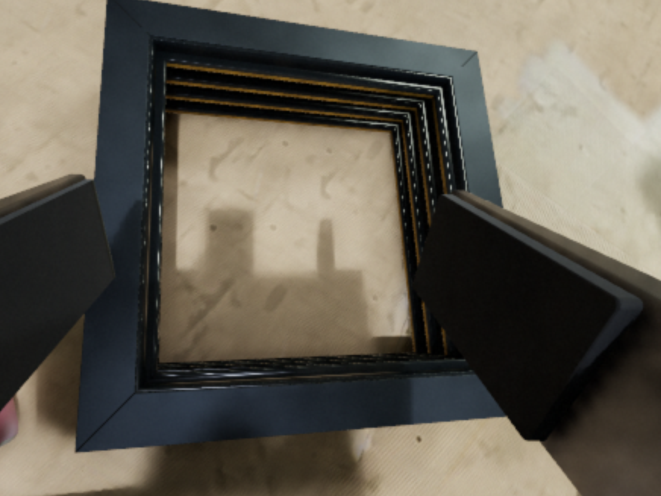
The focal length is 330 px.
[INFO] larger camera distance the surface at (396, 34) or the surface at (65, 434): The surface at (396, 34)
[INFO] farther from viewpoint the surface at (138, 96) vs the surface at (475, 248): The surface at (138, 96)
[INFO] front-most of the surface at (219, 78), the surface at (159, 120): The surface at (159, 120)
[INFO] depth reading for the surface at (460, 372): 7 in
[INFO] range the surface at (219, 78) to the surface at (138, 96): 2 in
